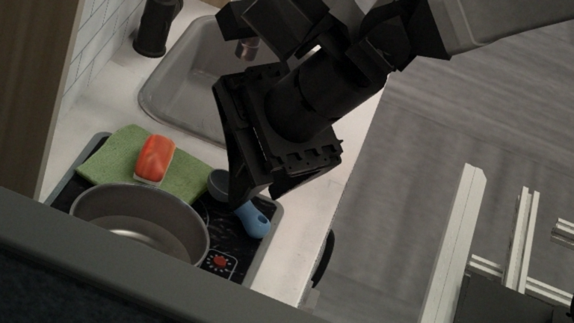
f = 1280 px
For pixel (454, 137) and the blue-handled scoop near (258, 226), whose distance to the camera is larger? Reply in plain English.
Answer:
Checking pixel (454, 137) against the blue-handled scoop near (258, 226), the farther from the camera turns out to be pixel (454, 137).
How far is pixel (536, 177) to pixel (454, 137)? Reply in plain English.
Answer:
The vector from pixel (536, 177) to pixel (454, 137) has a length of 0.19 m.
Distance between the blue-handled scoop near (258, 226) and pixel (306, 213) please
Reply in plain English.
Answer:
As the crow flies, the blue-handled scoop near (258, 226) to pixel (306, 213) is 0.09 m.
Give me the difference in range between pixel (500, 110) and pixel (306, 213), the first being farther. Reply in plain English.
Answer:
Subtracting the depth of pixel (306, 213) from that of pixel (500, 110) gives 1.59 m.
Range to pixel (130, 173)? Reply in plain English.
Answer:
Seen from the camera, pixel (130, 173) lies at a depth of 1.19 m.
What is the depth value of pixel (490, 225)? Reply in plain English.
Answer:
The distance between the camera and pixel (490, 225) comes out to 2.46 m.
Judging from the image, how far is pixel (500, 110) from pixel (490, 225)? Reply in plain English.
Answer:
A straight line from pixel (500, 110) to pixel (490, 225) would be 0.44 m long.
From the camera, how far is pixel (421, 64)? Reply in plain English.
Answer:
The distance between the lens and pixel (421, 64) is 2.89 m.
